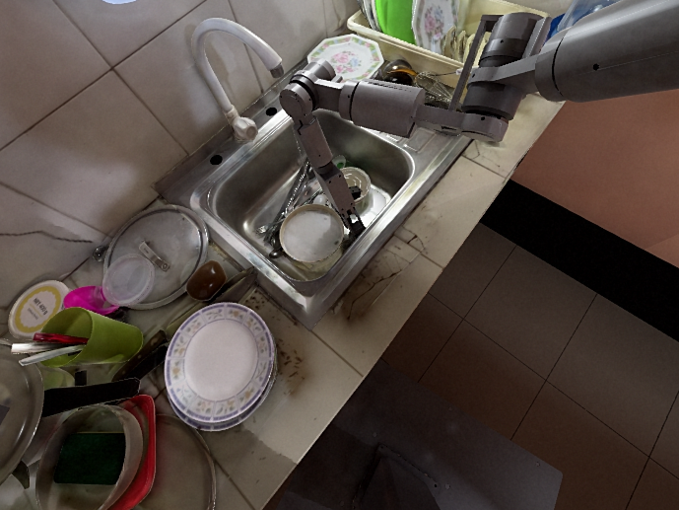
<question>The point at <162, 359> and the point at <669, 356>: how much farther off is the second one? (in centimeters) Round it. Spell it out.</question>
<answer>seventy-two centimetres</answer>
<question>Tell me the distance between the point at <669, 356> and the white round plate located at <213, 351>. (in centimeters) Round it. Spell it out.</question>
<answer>one hundred seventy-eight centimetres</answer>
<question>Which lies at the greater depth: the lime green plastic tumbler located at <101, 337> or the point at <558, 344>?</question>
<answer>the point at <558, 344></answer>
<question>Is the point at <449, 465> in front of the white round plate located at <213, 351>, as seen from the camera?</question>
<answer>no</answer>
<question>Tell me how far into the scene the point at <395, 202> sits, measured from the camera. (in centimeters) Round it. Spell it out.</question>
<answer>sixty-four centimetres</answer>
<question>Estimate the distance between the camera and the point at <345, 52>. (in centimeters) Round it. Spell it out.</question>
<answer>seventy-four centimetres</answer>
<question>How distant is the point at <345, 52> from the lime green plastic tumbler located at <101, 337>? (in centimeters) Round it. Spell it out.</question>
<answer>eighty-three centimetres</answer>
